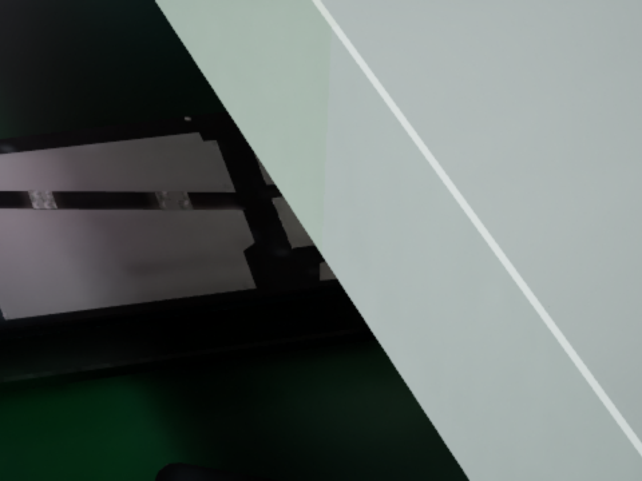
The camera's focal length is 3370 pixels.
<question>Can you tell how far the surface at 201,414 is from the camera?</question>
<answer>1.54 m</answer>
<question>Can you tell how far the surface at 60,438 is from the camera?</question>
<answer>1.53 m</answer>
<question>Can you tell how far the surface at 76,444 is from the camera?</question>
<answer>1.52 m</answer>
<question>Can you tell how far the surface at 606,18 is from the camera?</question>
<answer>0.90 m</answer>
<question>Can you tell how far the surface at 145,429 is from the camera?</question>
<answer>1.53 m</answer>
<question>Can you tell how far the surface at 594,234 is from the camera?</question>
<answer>0.82 m</answer>
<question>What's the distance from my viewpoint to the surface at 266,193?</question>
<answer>1.63 m</answer>
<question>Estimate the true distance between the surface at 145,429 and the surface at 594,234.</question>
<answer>0.73 m</answer>
